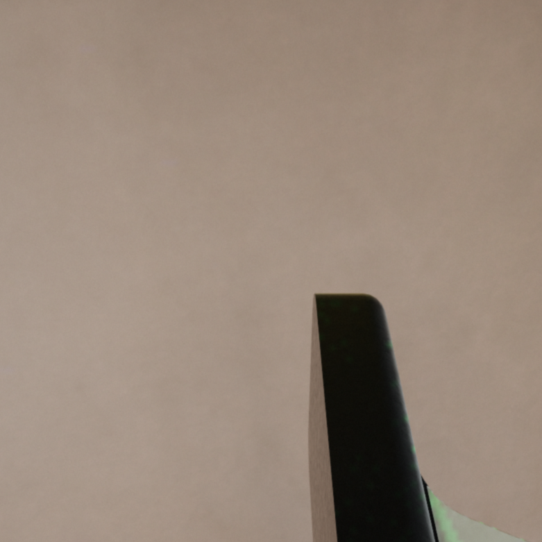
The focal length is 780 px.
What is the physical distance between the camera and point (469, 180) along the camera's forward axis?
1.087ft

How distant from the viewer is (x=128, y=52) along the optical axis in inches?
10.61

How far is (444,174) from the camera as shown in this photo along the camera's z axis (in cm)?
32.7

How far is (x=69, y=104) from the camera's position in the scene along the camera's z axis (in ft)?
0.899

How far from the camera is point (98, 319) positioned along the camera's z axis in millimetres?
323

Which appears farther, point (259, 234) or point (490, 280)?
point (490, 280)

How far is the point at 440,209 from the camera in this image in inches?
13.21

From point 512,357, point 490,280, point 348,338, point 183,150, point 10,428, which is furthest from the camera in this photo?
point 512,357

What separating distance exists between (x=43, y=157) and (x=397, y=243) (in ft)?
0.497

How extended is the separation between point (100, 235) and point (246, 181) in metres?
0.060

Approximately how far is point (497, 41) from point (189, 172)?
0.130m

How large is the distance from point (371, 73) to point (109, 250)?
0.123 metres

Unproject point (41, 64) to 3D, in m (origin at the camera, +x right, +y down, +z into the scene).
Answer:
(-0.078, -0.070, 0.265)

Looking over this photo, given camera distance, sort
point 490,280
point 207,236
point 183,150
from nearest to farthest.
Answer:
point 183,150 → point 207,236 → point 490,280

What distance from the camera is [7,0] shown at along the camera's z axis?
9.90 inches

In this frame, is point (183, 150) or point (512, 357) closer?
point (183, 150)

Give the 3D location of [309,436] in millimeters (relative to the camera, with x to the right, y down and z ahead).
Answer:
(4, 17, 80)

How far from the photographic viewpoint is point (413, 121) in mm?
310

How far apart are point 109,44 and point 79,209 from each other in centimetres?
6.4

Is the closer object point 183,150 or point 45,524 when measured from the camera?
point 183,150

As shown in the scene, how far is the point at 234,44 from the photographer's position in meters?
0.277

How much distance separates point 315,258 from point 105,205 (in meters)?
0.092

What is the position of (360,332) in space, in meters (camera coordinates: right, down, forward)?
(0.007, 0.005, 0.065)
